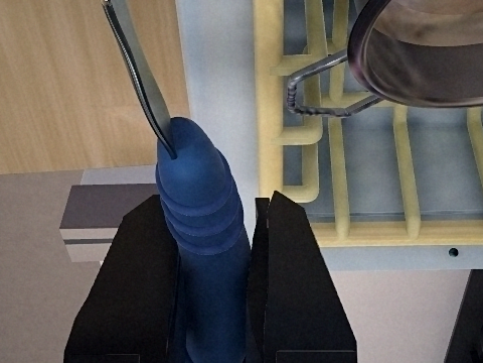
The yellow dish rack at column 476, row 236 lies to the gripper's right.
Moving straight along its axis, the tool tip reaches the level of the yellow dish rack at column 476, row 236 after 0.068 m.
